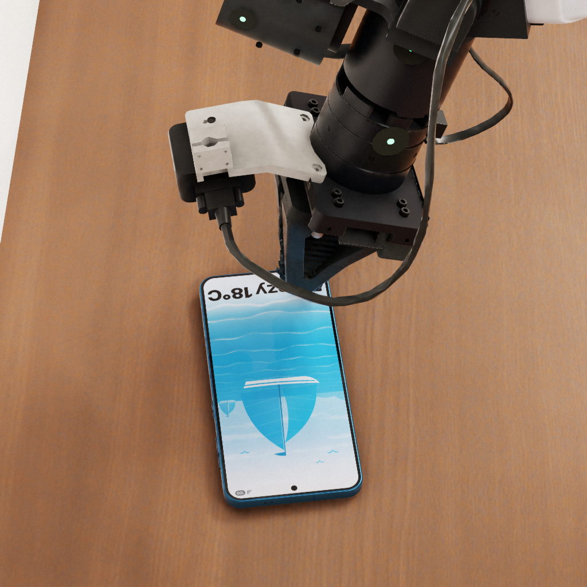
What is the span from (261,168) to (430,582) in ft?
0.77

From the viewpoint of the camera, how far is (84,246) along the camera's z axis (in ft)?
3.85

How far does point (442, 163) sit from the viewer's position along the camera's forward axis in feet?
3.97

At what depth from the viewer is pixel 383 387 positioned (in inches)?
43.49

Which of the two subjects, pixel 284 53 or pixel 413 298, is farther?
pixel 284 53

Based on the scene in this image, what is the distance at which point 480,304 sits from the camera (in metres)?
1.14

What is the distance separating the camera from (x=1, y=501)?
3.484 ft

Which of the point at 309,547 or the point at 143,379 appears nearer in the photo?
the point at 309,547

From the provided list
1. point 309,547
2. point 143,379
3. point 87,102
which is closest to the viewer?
point 309,547

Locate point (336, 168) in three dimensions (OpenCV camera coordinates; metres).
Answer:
(0.023, -0.067, 1.038)

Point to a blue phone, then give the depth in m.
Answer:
(285, 407), 1.086 m

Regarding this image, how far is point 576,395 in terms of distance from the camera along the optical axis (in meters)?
1.10

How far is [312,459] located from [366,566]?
69 mm

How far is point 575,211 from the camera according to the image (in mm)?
1184

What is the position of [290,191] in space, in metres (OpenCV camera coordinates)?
(-0.002, -0.055, 1.061)

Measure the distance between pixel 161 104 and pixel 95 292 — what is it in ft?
0.52

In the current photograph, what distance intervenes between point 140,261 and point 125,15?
8.40 inches

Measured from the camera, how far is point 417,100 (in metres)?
1.00
